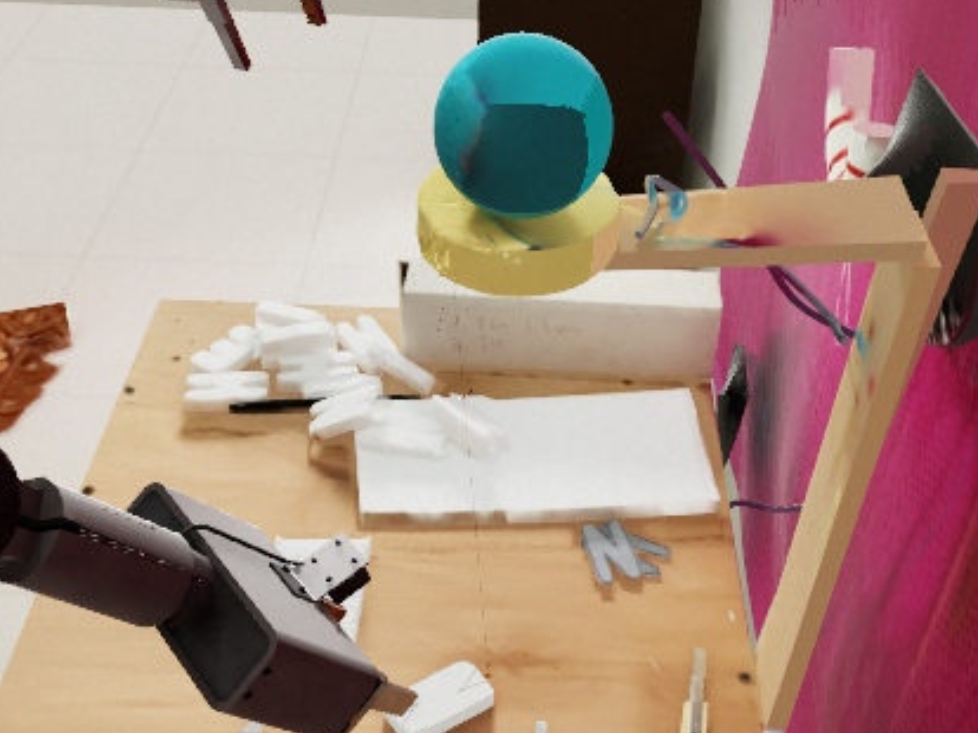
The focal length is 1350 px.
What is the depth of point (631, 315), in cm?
109.7
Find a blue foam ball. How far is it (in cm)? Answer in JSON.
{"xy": [537, 133], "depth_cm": 58.5}
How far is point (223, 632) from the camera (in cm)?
63.9
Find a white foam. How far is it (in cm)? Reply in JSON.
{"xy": [398, 438], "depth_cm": 101.8}
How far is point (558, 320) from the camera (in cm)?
110.4
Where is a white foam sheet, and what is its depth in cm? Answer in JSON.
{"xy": [575, 438], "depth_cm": 104.3}
